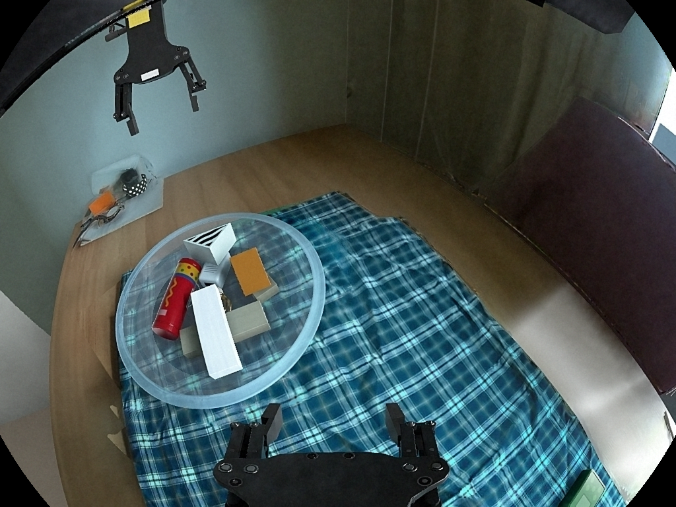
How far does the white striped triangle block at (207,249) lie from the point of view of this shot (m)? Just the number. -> 0.249
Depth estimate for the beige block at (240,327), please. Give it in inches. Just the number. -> 8.9
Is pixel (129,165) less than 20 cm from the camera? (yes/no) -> no
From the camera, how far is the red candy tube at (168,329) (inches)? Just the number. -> 8.1
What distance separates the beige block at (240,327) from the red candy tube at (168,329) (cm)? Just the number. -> 7.3
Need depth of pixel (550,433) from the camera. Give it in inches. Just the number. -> 6.0
